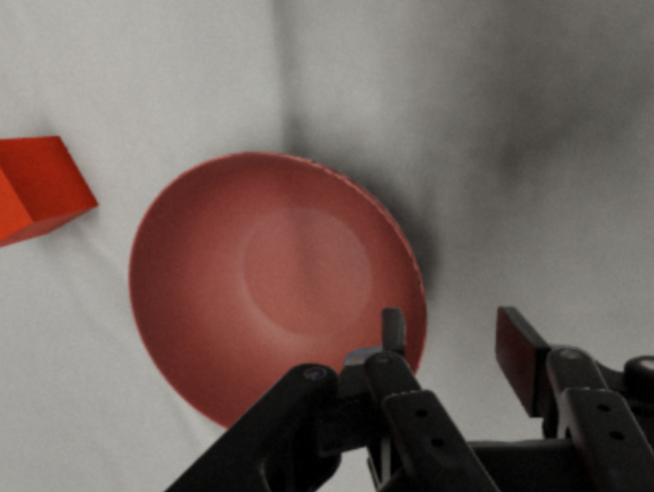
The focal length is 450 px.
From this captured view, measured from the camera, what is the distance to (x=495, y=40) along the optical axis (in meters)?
0.235

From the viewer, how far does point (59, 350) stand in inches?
15.45

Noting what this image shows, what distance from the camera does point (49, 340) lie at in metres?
0.392

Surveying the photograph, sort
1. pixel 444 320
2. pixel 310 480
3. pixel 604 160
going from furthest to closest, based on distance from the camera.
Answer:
pixel 444 320 > pixel 604 160 > pixel 310 480

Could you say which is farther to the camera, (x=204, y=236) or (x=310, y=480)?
(x=204, y=236)

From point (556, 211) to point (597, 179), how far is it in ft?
0.090

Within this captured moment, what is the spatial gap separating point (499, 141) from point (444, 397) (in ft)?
0.570

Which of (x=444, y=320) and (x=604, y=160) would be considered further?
(x=444, y=320)

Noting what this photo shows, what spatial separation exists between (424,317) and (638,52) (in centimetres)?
17.7

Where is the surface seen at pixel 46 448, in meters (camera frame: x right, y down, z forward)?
(-0.243, 0.179, 0.431)

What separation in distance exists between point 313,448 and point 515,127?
20.7 cm

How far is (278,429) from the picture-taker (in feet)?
0.316

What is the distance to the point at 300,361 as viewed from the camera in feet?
1.029

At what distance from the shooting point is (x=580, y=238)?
25.0cm

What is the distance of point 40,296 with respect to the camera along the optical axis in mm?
382

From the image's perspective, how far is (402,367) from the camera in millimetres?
117

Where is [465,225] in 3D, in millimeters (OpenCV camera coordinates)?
(86, -13, 268)
